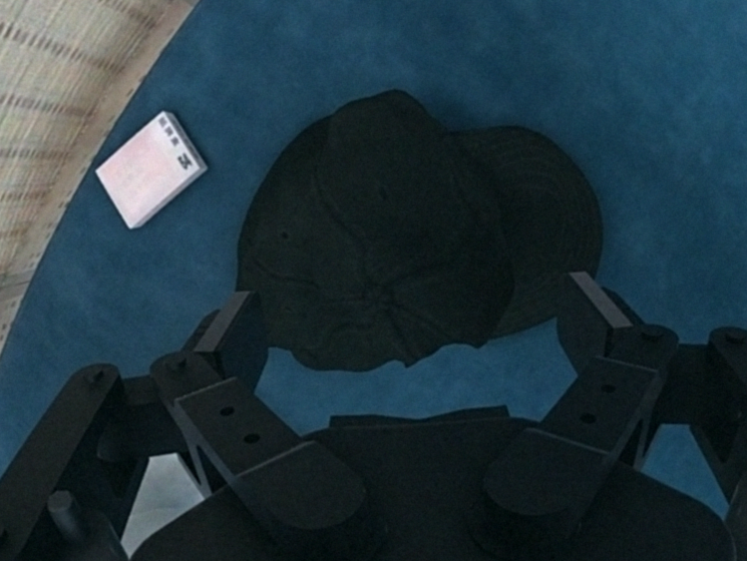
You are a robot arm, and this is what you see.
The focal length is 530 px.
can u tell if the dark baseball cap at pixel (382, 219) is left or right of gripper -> left
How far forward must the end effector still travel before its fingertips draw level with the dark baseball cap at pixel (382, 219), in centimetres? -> 9.1
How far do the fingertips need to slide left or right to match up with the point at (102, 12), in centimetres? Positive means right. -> -27.6
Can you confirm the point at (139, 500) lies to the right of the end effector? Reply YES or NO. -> NO.
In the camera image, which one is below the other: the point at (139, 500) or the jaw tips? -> The point at (139, 500).
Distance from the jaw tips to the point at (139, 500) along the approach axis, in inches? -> 4.5
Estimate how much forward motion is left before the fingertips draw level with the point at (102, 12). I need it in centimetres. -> 30.8
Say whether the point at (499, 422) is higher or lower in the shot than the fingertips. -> Lower.
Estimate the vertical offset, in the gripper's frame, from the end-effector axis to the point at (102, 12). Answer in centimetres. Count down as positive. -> -13.9
